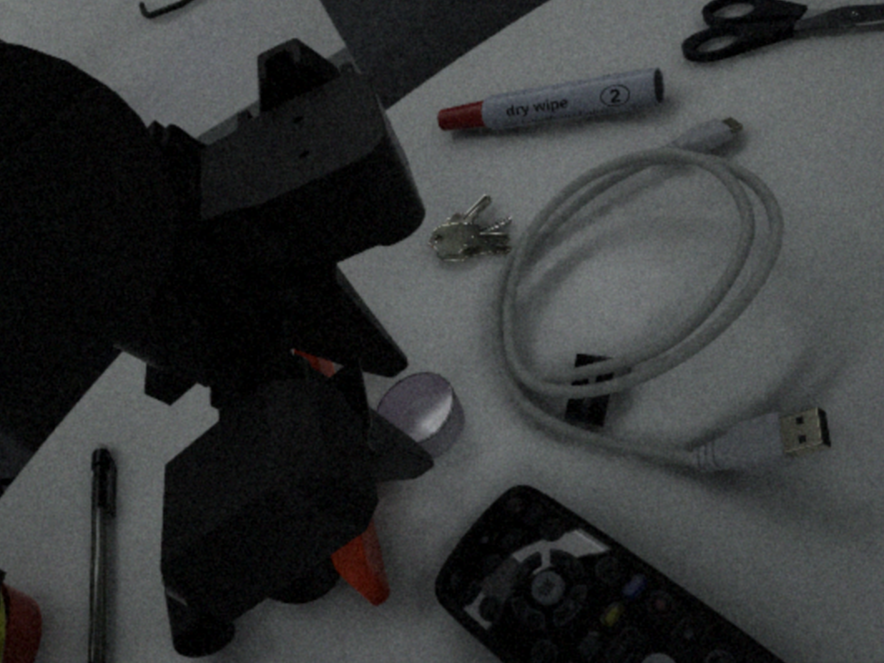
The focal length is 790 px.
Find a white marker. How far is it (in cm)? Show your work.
Position in the image: (585, 100)
Edges: (482, 115), (664, 85)
Apparent size = sqrt((664 - 482)^2 + (115 - 85)^2) = 184 px
Actual size: about 9.6 cm
Depth = focal length * actual size / apparent size = 790 * 9.6 / 184 = 41.2 cm
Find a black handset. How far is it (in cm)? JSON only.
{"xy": [607, 647], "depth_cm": 21.8}
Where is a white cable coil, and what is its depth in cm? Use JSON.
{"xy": [702, 133], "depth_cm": 35.3}
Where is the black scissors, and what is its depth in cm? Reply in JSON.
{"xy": [793, 17], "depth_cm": 38.5}
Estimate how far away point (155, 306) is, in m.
0.223
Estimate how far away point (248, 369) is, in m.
0.241
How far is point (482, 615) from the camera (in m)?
0.241
